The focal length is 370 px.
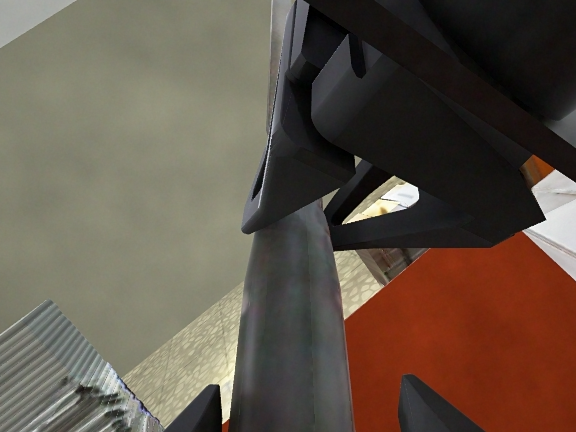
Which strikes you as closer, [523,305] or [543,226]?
[523,305]

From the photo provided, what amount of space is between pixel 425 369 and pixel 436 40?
19.9 centimetres

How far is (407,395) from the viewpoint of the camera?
8.9 centimetres

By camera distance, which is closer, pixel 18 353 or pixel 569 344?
pixel 569 344

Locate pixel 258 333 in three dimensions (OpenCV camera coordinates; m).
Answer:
(-0.008, 0.034, 0.105)

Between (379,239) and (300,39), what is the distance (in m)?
0.069

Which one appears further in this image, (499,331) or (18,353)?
(18,353)

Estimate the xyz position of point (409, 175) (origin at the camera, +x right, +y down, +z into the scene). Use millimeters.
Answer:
(29, -10, 86)

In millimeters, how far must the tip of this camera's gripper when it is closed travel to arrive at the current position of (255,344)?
20

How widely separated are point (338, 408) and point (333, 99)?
75 millimetres

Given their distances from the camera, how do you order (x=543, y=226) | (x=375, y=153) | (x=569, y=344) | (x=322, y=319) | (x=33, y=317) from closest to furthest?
(x=375, y=153) < (x=322, y=319) < (x=569, y=344) < (x=543, y=226) < (x=33, y=317)

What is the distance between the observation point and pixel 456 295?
8.77 inches

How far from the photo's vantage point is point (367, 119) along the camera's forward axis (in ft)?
0.243

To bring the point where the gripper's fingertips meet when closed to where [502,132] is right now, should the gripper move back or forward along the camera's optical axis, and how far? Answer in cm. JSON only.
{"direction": "back", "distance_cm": 2.3}

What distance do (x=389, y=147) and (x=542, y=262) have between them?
0.201 m

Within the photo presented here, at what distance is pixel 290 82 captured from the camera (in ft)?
0.290

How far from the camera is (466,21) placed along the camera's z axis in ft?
0.223

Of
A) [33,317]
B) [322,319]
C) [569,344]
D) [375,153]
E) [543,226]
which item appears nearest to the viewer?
[375,153]

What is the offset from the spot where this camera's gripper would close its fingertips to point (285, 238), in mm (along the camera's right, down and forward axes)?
(-7, -41, 30)

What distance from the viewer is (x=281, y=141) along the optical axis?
78mm

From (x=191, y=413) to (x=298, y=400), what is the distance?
1.02 inches

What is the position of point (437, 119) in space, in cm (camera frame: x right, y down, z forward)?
(3.1, -2.0, 7.5)

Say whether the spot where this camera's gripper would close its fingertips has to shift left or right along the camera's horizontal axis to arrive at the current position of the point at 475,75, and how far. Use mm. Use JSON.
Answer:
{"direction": "right", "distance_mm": 28}

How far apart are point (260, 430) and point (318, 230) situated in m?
0.068

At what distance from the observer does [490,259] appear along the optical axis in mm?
227

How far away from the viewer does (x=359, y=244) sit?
13.6 cm

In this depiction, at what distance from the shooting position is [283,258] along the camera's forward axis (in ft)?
0.395
